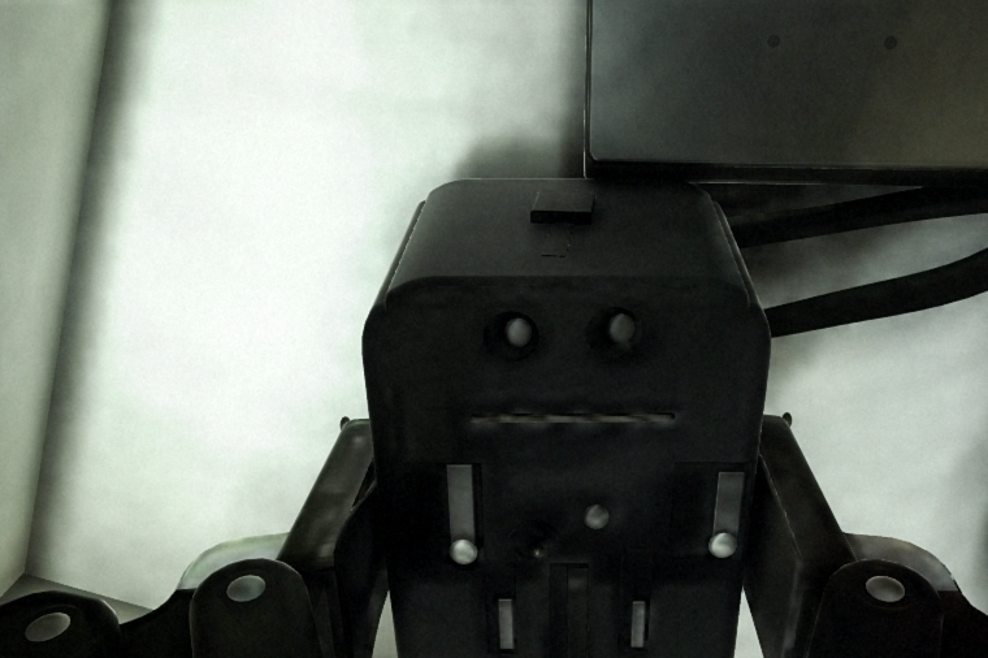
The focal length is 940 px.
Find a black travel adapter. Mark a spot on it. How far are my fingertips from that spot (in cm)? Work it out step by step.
Where the fingertips would meet: at (566, 467), depth ~ 14.9 cm
Black travel adapter: at (584, 514), depth ~ 12.1 cm
Forward = object depth - fingertip depth = 12.1 - 14.9 = -2.8 cm
Right of the fingertips ~ 0.2 cm
Down from the fingertips ~ 0.3 cm
Total distance = sqrt(forward**2 + right**2 + down**2) = sqrt((-2.8)**2 + 0.2**2 + 0.3**2) = 2.8 cm
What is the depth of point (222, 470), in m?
0.184
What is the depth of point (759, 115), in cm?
13.5
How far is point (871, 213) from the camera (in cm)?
14.4
